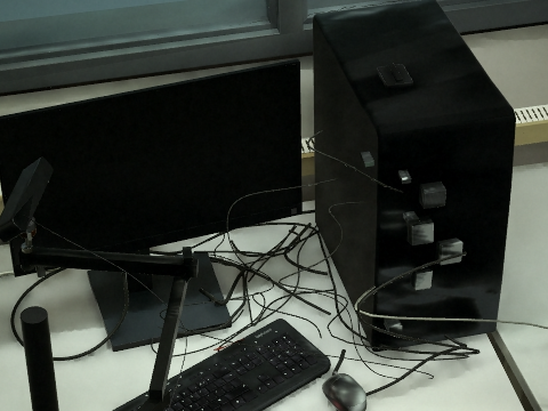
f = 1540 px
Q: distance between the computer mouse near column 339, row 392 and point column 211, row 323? 32 centimetres.
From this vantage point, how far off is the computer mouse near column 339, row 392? 275 centimetres.
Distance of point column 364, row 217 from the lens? 279 centimetres.
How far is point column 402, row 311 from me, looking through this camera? 284 centimetres.
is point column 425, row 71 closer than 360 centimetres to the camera Yep.
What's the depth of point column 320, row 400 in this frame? 279 centimetres.
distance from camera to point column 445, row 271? 281 centimetres.
